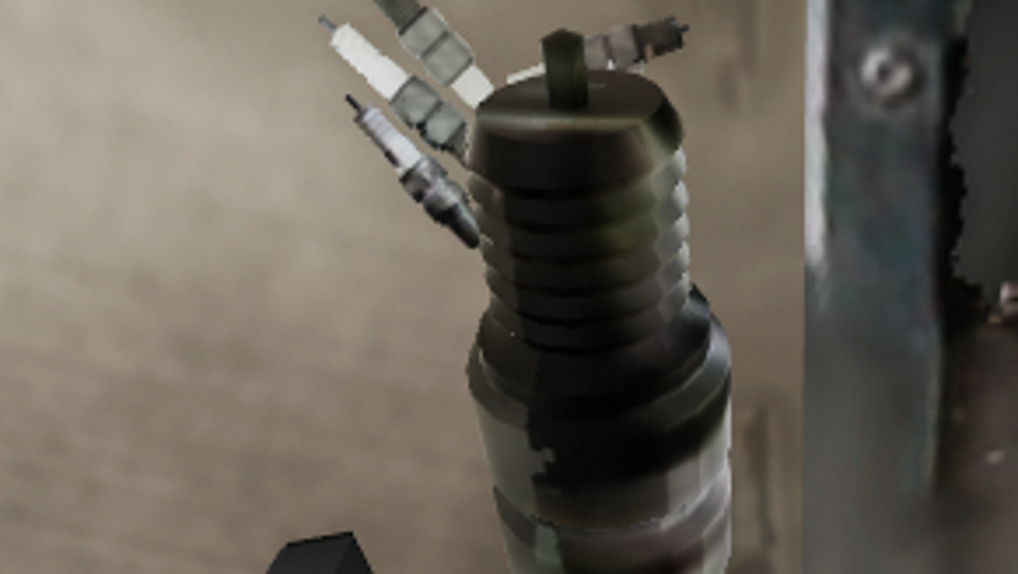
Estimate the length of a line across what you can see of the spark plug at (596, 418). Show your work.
True size: about 1.7 cm
Edge pixels: (482, 442), (730, 392)
Apparent size = sqrt((730 - 482)^2 + (442 - 392)^2) = 253 px
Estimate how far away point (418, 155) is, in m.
0.36
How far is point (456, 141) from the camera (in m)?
0.35
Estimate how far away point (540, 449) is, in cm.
5.7
